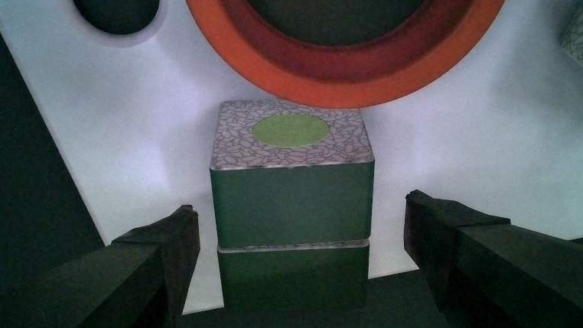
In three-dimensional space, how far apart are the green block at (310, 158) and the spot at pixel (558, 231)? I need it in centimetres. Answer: 10.3 cm
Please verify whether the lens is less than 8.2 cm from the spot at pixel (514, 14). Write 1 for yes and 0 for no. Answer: 0
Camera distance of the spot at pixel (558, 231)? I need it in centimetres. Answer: 18.5 cm
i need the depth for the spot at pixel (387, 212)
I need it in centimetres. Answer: 17.9 cm
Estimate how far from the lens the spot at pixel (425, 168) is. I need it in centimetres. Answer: 17.1 cm
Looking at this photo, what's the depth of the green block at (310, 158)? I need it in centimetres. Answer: 12.7 cm
